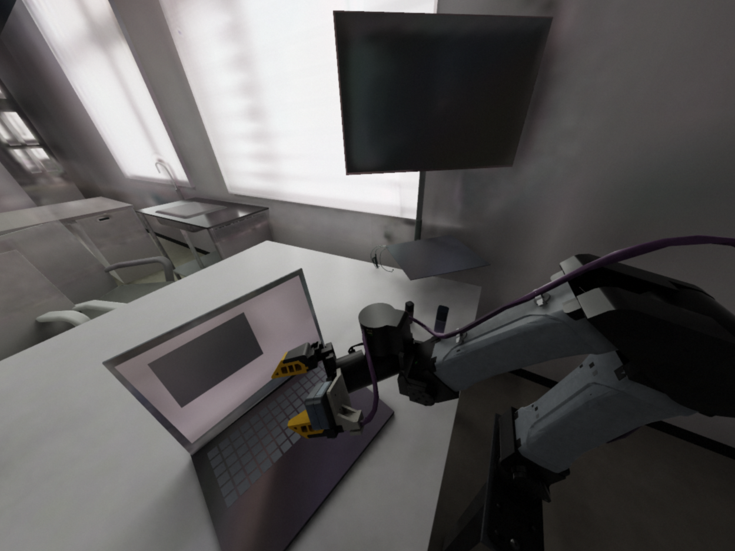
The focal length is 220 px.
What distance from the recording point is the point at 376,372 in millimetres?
343

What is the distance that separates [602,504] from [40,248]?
116.41 inches

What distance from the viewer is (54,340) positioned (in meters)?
0.745

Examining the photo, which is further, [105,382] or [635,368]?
[105,382]

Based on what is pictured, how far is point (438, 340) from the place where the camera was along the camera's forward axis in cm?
32.8

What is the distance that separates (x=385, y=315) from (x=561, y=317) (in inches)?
7.67

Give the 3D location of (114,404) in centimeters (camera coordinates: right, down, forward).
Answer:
(-62.4, 32.3, 55.1)

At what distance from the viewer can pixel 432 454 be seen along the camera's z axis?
437 millimetres

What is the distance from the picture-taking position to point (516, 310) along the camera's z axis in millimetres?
239

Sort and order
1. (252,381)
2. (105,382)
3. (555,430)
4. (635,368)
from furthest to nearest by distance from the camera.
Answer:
(105,382), (252,381), (555,430), (635,368)

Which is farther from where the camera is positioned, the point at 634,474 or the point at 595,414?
the point at 634,474

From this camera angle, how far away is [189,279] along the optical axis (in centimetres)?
104.2

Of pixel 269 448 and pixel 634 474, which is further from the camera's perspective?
pixel 634 474

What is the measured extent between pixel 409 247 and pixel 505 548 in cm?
82.2

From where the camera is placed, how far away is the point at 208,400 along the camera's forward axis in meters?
0.449

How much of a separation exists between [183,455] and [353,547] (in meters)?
0.376

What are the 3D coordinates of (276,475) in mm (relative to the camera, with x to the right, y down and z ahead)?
(-168, 375, 413)

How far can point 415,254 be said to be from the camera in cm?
91.2

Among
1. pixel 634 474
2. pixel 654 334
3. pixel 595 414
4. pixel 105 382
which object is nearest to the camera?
pixel 654 334

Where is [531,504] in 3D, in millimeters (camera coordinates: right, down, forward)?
(265, 371, 355)

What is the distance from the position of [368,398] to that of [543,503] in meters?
1.013

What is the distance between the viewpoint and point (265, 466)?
42.5cm

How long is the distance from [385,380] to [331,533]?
277 millimetres
